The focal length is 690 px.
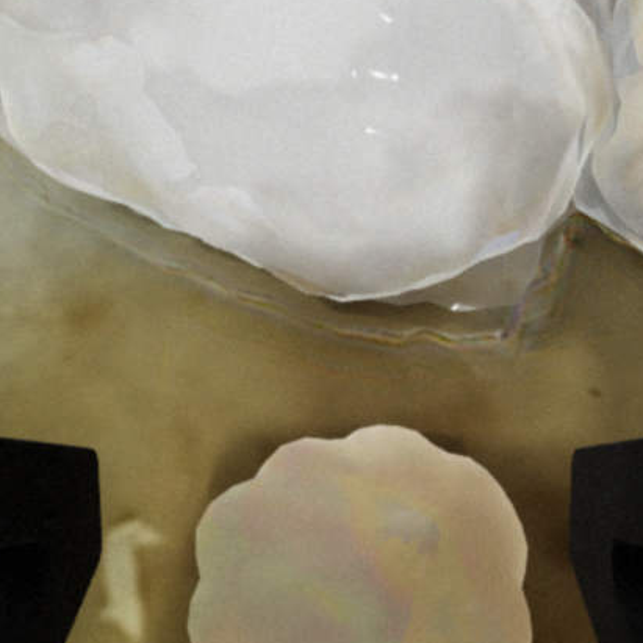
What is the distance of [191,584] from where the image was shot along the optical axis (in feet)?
0.368

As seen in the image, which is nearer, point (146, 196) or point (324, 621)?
point (324, 621)

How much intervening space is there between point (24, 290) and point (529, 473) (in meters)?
0.107

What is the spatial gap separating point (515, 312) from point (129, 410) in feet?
0.268

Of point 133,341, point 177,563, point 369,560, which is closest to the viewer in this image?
point 369,560

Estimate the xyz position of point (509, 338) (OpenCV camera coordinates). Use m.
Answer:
(0.040, 0.004, 0.144)

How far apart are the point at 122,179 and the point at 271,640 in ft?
0.278

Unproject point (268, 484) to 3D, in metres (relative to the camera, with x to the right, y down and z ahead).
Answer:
(-0.006, 0.020, 0.088)

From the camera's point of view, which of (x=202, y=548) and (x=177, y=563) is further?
(x=177, y=563)

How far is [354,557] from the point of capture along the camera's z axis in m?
0.077

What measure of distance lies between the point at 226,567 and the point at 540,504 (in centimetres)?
6.3

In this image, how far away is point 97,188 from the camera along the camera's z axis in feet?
0.443

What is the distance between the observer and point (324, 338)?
14.2cm

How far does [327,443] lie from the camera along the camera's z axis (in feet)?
0.305

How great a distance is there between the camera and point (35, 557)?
76 millimetres

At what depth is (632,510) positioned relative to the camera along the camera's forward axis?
2.61 inches

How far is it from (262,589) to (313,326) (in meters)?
0.071

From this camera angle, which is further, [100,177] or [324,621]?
[100,177]

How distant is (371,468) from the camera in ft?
0.284

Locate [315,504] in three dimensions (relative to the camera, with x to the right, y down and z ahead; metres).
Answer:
(-0.001, 0.022, 0.083)

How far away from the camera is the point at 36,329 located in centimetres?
14.0

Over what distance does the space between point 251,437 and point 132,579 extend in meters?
0.030

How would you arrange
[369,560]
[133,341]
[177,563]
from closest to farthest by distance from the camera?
[369,560]
[177,563]
[133,341]
